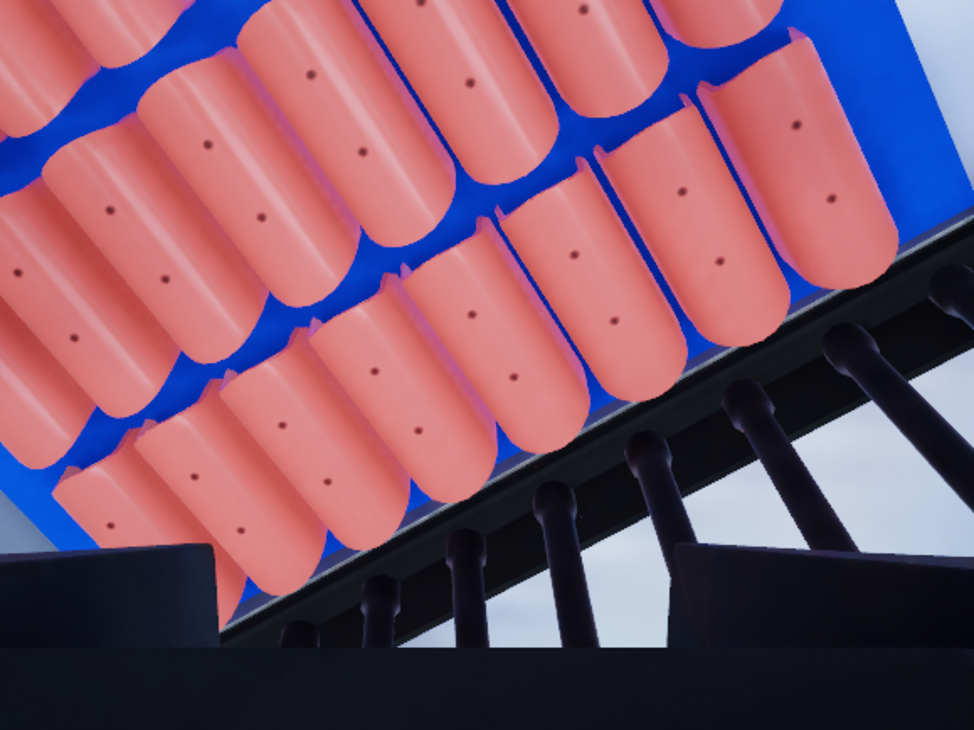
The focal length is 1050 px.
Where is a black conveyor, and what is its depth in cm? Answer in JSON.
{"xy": [889, 392], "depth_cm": 32.6}
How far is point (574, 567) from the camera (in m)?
0.35
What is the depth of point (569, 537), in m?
0.37
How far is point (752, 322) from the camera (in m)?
0.32
